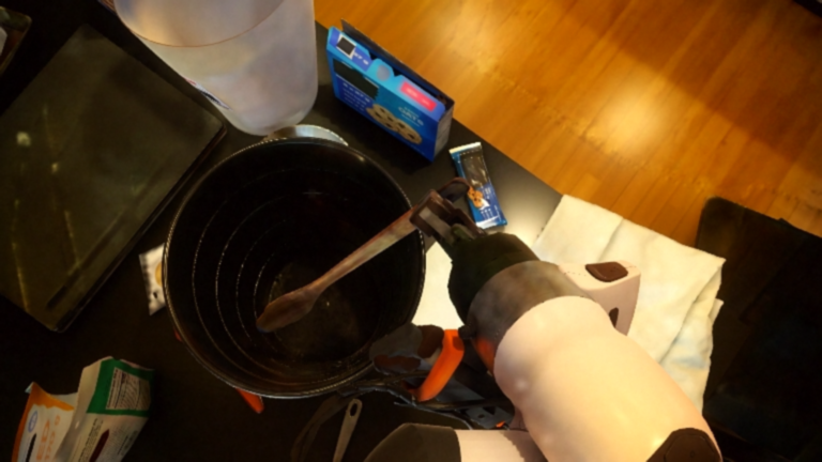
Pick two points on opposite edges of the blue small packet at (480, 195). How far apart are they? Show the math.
True size ≈ 13.3 cm
Opposite edges: (464, 145), (491, 225)
Apparent size = √((491 - 464)² + (225 - 145)²) = 84 px
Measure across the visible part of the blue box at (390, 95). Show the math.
True size ≈ 21.4 cm
Opposite edges: (326, 48), (448, 137)
Apparent size = √((448 - 326)² + (137 - 48)²) = 151 px
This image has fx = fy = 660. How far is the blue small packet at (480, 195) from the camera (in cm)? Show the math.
Distance from the camera = focal length × true size / apparent size = 660 × 13.3 / 84 = 104.5 cm
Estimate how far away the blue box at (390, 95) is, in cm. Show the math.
Distance from the camera = focal length × true size / apparent size = 660 × 21.4 / 151 = 93.5 cm
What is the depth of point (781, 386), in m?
1.221
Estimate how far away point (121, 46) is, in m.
1.066
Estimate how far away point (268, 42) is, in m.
0.761
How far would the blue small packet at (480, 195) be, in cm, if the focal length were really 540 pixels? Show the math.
Distance from the camera = focal length × true size / apparent size = 540 × 13.3 / 84 = 85.5 cm
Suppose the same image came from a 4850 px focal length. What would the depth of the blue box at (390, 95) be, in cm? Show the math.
Distance from the camera = focal length × true size / apparent size = 4850 × 21.4 / 151 = 687.4 cm
